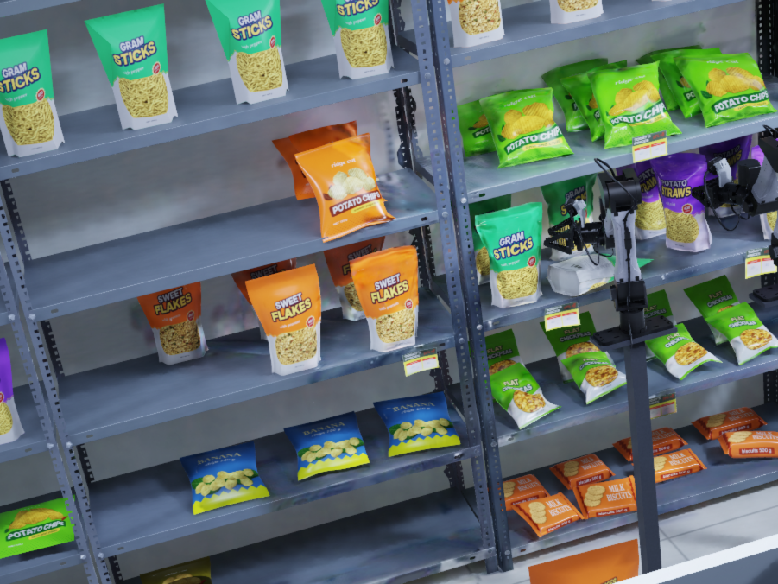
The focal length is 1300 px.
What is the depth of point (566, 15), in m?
3.40
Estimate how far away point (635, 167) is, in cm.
388.2
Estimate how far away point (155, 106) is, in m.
3.23
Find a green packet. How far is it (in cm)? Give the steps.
Position in the image: (510, 228)
Endpoints: (507, 209), (526, 304)
Size in the image = √((526 - 507)² + (304 - 209)²) = 97 px
Physical size ≈ 28.0 cm
Depth = focal length · physical size / size in the image = 1300 · 28.0 / 97 = 375.3 cm
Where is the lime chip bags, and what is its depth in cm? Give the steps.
Position in the image: (528, 122)
Endpoints: (492, 136), (553, 119)
Size in the image = √((553 - 492)² + (136 - 119)²) = 63 px
Physical size ≈ 17.3 cm
Depth = focal length · physical size / size in the image = 1300 · 17.3 / 63 = 357.0 cm
